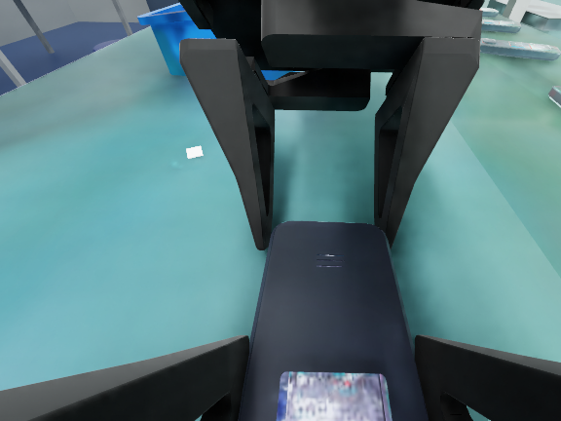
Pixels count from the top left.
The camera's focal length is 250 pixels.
In camera coordinates, the black back cover at <330, 305> has a depth of 7.7 centimetres.
The vector from the black back cover at <330, 305> to the grey rectangular slab at <535, 15> has a length of 83.3 centimetres.
Along the camera's viewing axis, the grey rectangular slab at <535, 15> is 48.0 centimetres out.
Looking through the camera, the point at <413, 140> is about 8.2 centimetres away.
The extra depth of the point at <518, 43> over the point at <385, 108> is 21.3 centimetres.
Between the point at <90, 105> and the point at <549, 22>, the more distant from the lens is the point at <549, 22>.
Looking at the point at <362, 360> and the point at <6, 363>, the camera sits closer to the point at <362, 360>.
As the crow flies, the point at <362, 360> to the point at <413, 140> is 7.2 centimetres.
